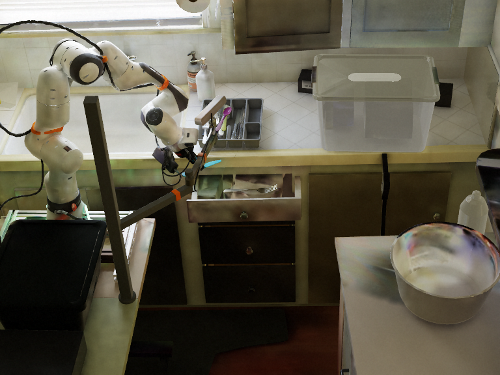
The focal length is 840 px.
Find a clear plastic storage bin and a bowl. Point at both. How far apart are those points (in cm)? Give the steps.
Clear plastic storage bin: pixel (379, 129), depth ≈ 318.3 cm
Bowl: pixel (436, 281), depth ≈ 275.2 cm
Gap across the image ≈ 54.3 cm
Depth gap = 318.3 - 275.2 = 43.1 cm
Total distance = √(gap across the image² + depth gap²) = √(54.3² + 43.1²) = 69.3 cm
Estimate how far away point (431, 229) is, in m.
2.726
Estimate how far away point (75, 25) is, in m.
3.567
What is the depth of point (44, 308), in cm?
259.3
